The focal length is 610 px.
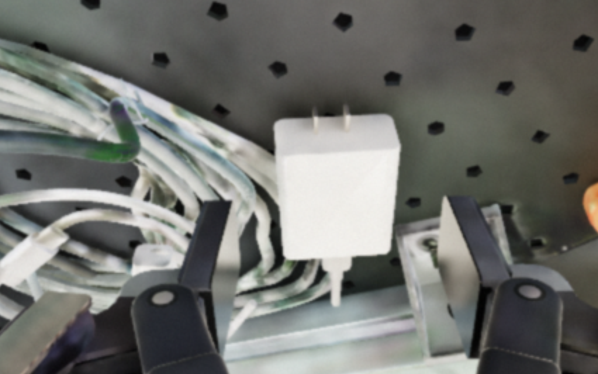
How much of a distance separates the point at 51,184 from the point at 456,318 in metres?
0.156

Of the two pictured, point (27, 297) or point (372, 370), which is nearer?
point (372, 370)

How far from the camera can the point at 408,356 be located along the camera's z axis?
237 mm

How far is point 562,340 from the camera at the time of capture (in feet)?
0.354

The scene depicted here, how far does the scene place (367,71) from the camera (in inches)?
7.33

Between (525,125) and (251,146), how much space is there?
0.091 metres

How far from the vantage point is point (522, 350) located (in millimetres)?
97

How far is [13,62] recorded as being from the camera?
17.4 centimetres

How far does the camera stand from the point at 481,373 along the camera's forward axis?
0.089 meters

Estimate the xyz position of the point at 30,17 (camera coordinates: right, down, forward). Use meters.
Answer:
(-0.077, -0.049, 0.177)

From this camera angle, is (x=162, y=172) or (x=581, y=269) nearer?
(x=162, y=172)

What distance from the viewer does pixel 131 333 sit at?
4.42 inches

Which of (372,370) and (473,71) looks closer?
(473,71)

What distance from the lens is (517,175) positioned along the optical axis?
0.215 m

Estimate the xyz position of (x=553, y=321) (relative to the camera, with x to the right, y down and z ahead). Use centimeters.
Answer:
(4.4, 2.3, 10.4)

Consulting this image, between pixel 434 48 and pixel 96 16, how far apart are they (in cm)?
9.9

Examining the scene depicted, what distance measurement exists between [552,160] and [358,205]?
0.236ft
